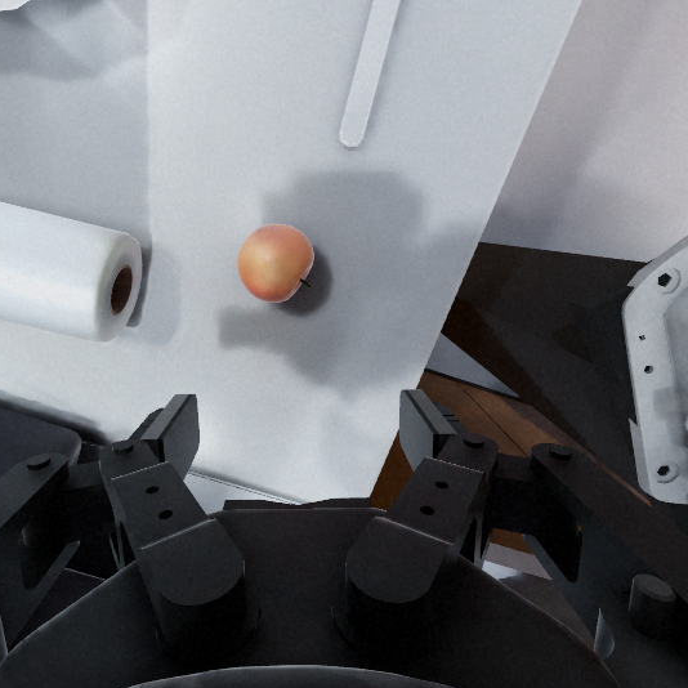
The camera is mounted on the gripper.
> Which is at less depth: the surface at (147, 604) or the orange-red fruit at (282, 260)? Format: JSON
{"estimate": "surface at (147, 604)"}
> Which is at less depth: the surface at (513, 463) or the surface at (199, 7)? Format: JSON
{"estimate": "surface at (513, 463)"}
> Which is at less depth: the surface at (363, 191) or the surface at (389, 501)? Format: JSON
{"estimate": "surface at (363, 191)"}
> Which is at less depth: the surface at (360, 604) or the surface at (557, 97)? Format: JSON
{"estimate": "surface at (360, 604)"}
> What's the spatial distance between the surface at (513, 463) and the orange-red fruit at (282, 260), in cm? Format: JSON
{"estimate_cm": 15.2}
> Distance of the surface at (389, 501) relative to the surface at (557, 97), in cm? Format: JSON
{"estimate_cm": 102.2}
